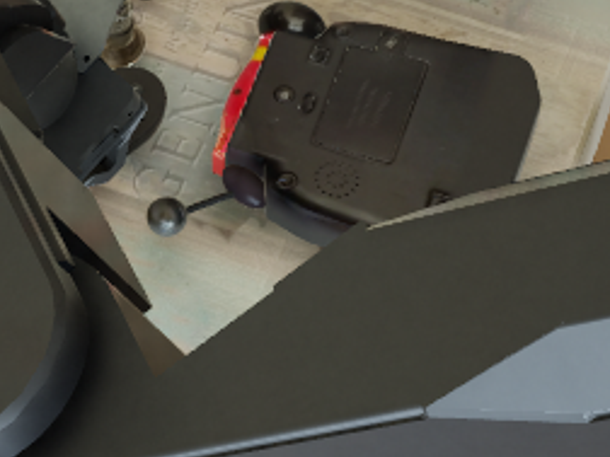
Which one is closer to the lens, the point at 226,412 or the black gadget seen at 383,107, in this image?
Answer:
The point at 226,412
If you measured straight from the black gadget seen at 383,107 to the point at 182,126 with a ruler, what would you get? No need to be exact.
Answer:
12 cm
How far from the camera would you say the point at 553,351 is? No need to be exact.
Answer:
66 cm
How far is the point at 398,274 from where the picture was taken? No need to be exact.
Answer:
70 cm
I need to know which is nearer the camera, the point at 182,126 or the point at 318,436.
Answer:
The point at 318,436
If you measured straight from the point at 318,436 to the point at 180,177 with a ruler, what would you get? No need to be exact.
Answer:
53 cm
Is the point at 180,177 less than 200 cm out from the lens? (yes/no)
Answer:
Yes
